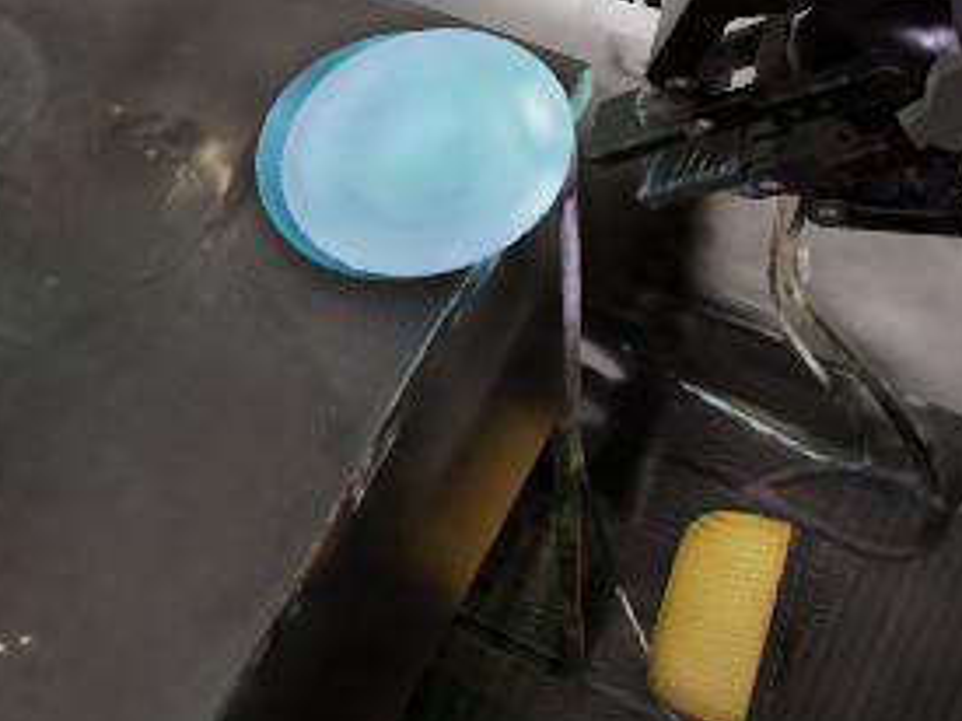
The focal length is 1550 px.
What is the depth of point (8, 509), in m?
0.489
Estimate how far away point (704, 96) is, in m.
0.421
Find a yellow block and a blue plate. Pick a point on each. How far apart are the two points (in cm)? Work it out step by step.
Yellow block: at (715, 656), depth ≈ 109.3 cm
Blue plate: at (369, 194), depth ≈ 51.4 cm
Gap across the image ≈ 41.2 cm
Depth gap = 109.3 - 51.4 = 57.9 cm
Straight-line distance = √(gap across the image² + depth gap²) = √(41.2² + 57.9²) = 71.1 cm
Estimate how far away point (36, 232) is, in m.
0.542
